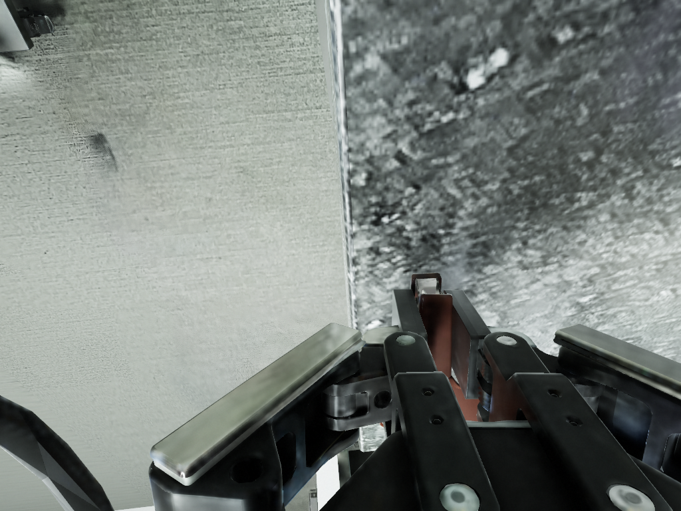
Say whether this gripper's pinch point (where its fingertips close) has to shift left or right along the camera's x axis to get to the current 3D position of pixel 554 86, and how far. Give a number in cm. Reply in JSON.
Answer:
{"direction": "right", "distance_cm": 3.1}

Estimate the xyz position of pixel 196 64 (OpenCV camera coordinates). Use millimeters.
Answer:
(-302, -402, 960)

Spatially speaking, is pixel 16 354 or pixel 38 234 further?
pixel 16 354

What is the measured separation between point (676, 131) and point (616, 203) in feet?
0.099

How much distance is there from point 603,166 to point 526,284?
0.060 metres

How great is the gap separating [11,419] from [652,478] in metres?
0.103

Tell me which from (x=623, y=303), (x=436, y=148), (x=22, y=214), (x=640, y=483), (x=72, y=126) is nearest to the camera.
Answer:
(x=640, y=483)

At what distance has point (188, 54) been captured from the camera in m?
0.945

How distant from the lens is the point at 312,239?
52.57 inches

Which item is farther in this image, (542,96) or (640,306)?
(640,306)

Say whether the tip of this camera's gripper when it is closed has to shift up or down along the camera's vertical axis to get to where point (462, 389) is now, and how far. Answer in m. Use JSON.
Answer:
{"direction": "down", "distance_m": 0.020}

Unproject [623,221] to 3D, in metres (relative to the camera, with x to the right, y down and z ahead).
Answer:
(0.108, -0.013, 0.175)

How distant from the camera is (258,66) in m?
0.975

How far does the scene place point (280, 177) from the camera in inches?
46.29

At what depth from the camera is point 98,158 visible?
1.092 metres

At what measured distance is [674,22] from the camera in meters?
0.124

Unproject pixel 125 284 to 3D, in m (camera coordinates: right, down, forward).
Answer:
(-0.658, 0.088, 1.398)

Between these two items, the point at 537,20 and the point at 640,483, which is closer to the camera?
the point at 640,483

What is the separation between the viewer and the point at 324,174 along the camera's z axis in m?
1.182

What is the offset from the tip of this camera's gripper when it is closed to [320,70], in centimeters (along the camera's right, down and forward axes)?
(-7.5, -42.4, 82.1)

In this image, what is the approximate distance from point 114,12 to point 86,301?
2.966 feet

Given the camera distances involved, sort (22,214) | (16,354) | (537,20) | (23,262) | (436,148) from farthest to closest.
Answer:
(16,354) > (23,262) > (22,214) > (436,148) > (537,20)

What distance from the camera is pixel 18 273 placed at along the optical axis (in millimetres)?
1327

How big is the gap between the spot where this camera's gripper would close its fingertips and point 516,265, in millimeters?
47

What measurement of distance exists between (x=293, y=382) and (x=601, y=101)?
12.2cm

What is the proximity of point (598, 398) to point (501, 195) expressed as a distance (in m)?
0.072

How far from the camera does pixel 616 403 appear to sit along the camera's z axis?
11.7 cm
